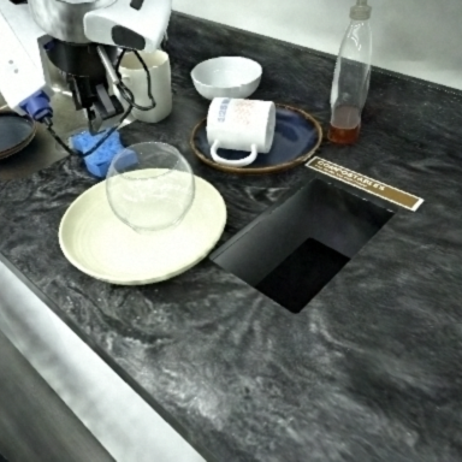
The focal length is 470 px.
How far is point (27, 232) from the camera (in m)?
0.684
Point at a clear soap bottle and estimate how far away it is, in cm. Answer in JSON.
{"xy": [355, 96], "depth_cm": 73.5}
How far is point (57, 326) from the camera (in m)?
0.695
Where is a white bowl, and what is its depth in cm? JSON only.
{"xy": [238, 77], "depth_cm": 97.7}
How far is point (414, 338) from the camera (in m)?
0.520
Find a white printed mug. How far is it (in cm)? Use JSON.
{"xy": [255, 122], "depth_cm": 72.4}
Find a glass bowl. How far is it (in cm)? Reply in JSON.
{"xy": [147, 187], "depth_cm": 58.3}
